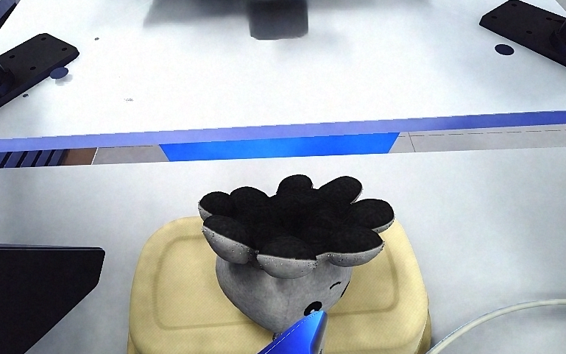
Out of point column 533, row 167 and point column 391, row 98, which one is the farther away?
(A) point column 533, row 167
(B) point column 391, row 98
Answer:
B
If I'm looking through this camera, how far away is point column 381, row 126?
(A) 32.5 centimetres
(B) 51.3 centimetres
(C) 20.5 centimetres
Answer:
A
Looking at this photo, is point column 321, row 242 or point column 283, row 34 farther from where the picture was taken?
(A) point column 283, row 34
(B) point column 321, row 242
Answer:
A
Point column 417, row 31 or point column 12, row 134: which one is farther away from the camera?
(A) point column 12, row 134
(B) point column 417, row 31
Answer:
B
